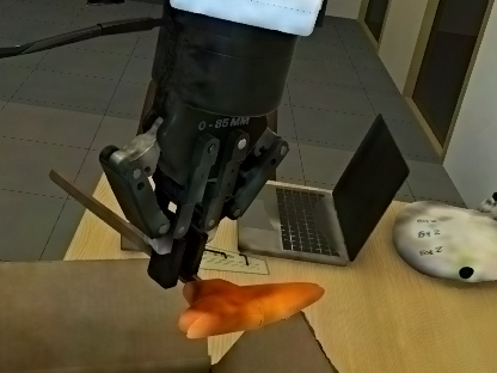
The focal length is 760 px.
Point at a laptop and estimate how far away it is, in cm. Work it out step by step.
Position in the image: (374, 177)
Edge pixels: (258, 254), (405, 163)
Apparent size = √((405 - 258)² + (254 - 163)²) = 173 px
Physical size ≈ 30.5 cm
Distance from the camera = focal length × physical size / apparent size = 760 × 30.5 / 173 = 134.0 cm
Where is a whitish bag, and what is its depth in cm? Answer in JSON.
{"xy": [480, 256], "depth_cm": 139.4}
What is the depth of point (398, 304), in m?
1.306
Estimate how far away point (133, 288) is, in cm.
69.5
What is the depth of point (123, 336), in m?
0.679
